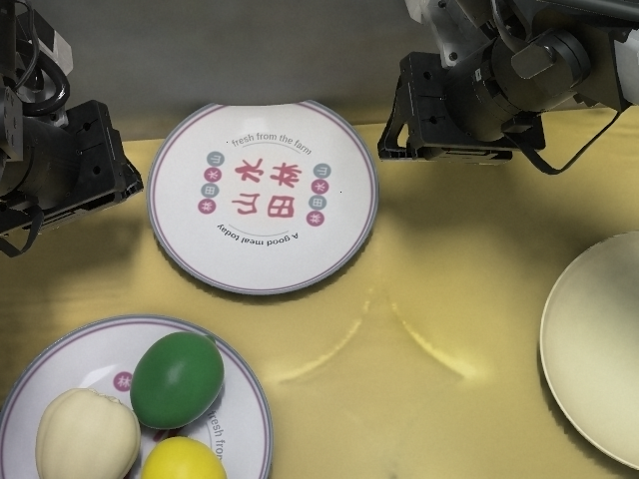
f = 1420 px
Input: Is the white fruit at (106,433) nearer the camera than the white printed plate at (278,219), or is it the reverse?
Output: the white fruit
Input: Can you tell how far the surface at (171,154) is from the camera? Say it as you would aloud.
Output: one hundred eleven centimetres
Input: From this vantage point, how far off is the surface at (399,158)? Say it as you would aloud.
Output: ninety-eight centimetres
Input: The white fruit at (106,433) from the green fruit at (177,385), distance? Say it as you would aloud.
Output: six centimetres
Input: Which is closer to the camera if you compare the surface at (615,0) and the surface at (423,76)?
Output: the surface at (615,0)
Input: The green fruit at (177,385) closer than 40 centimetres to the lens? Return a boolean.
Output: false
